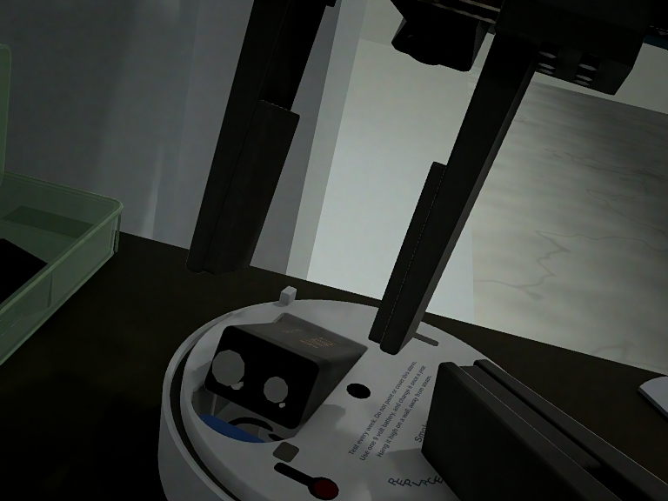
### Nearer to camera: the point at 283,318, or the point at 297,15? Answer in a sentence.
It looks like the point at 297,15 is nearer.

### Give an estimate of the distance between the point at 532,52 and the point at 297,15. Round it. Answer in a sentence.
That's roughly 5 centimetres.

### What depth does the camera see the point at 420,473 at? Round it. Tell me briefly.
Around 17 centimetres.

